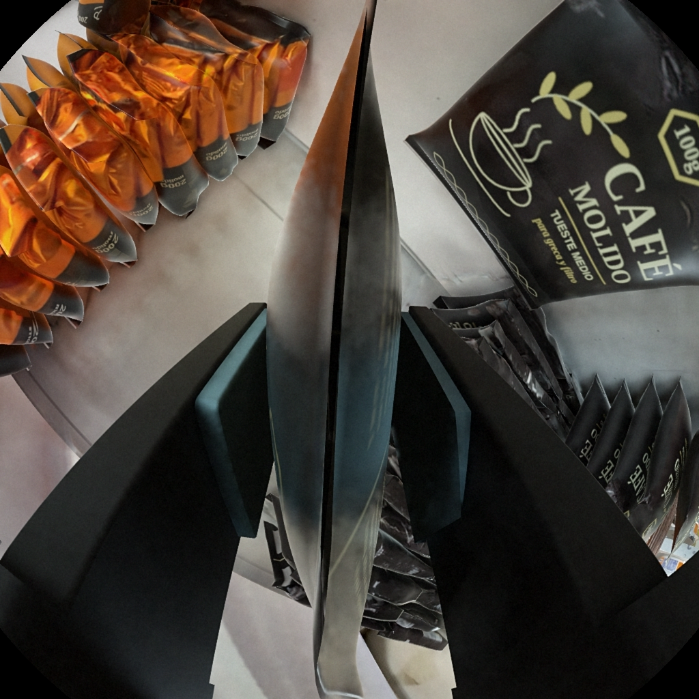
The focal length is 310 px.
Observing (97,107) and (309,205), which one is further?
(97,107)

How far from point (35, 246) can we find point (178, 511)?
19.4 cm

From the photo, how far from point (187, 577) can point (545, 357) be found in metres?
0.291

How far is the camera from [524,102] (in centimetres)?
6.3

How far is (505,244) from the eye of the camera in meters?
0.118

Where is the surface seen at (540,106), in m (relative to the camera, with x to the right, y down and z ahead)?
(0.058, -0.074, 0.060)

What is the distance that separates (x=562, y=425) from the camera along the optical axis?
254mm

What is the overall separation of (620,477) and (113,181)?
396mm

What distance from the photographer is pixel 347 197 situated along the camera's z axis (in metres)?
0.079

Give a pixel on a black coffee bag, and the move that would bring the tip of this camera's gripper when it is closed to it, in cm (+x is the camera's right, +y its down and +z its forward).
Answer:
(319, 386), offset (0.1, -0.1, -5.2)

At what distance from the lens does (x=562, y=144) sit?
6.5cm

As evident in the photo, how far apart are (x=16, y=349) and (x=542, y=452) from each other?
0.974ft

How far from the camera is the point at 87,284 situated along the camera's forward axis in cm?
17.5

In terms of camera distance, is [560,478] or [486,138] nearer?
[560,478]

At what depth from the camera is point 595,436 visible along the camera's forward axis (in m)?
0.207

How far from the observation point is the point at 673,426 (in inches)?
5.10

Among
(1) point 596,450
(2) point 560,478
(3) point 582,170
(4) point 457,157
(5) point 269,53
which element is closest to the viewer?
(2) point 560,478

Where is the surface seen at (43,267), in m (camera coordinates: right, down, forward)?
(-0.185, -0.050, 0.115)
